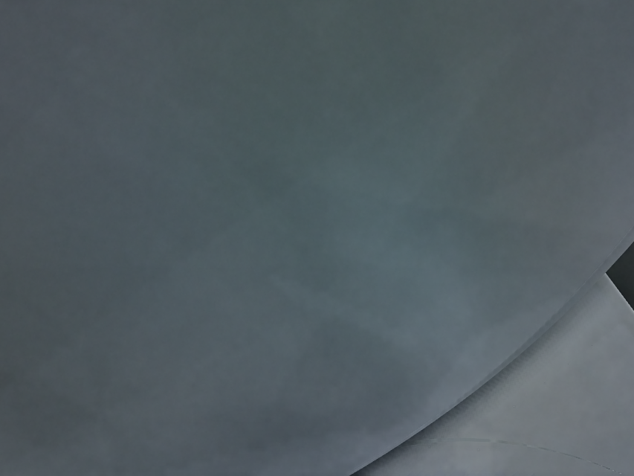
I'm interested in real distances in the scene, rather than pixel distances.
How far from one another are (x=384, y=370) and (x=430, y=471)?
0.106ft

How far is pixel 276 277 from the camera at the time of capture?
3.4 cm

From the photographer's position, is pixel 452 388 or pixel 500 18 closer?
pixel 500 18

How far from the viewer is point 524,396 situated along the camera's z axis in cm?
7.6

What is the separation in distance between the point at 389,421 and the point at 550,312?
0.020 metres

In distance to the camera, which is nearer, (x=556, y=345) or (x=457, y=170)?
(x=457, y=170)

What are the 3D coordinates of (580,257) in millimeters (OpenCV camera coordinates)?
(24, 2, 48)

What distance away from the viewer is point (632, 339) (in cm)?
7.9

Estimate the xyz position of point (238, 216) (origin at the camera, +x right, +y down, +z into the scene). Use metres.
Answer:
(-0.004, -0.001, 0.029)

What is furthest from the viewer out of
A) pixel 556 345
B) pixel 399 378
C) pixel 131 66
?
pixel 556 345

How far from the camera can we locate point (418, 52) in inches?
1.05

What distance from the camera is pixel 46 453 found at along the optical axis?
37mm

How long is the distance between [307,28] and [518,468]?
69mm

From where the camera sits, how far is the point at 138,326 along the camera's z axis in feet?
0.106

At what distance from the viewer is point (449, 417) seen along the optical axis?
0.246 ft

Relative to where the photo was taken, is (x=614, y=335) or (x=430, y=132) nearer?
(x=430, y=132)

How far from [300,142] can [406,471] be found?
0.194ft

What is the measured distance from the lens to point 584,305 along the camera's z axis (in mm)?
81

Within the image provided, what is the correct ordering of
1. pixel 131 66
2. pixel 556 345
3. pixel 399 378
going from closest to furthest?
pixel 131 66 < pixel 399 378 < pixel 556 345

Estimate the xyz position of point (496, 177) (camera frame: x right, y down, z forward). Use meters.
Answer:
(0.012, -0.004, 0.036)

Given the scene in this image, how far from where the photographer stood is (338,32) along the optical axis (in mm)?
24

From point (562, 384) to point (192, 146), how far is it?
7.0 centimetres
